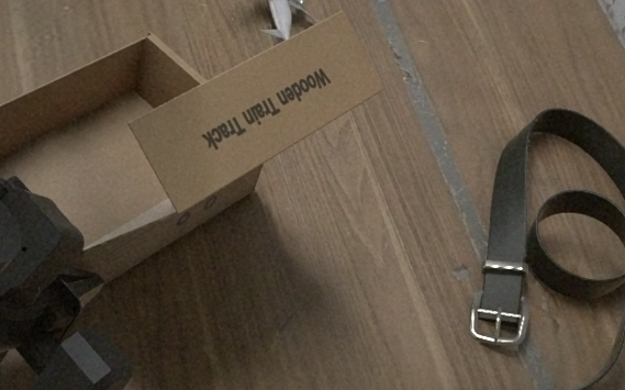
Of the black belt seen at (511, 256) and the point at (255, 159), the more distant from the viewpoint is the black belt seen at (511, 256).
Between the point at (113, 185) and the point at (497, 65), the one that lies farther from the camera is the point at (497, 65).
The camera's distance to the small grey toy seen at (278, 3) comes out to 45.5 inches.
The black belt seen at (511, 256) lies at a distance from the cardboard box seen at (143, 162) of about 12.2 inches.
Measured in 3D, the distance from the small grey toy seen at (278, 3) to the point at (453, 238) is 10.8 inches.
